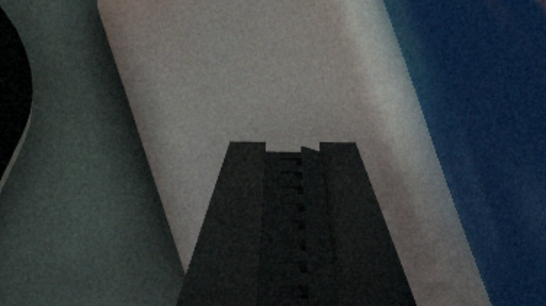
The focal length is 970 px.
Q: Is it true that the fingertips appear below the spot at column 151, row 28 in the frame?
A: yes
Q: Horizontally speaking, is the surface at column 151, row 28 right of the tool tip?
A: no
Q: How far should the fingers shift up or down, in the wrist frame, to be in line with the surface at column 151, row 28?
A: up: 7 mm
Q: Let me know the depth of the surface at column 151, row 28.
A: roughly 148 mm
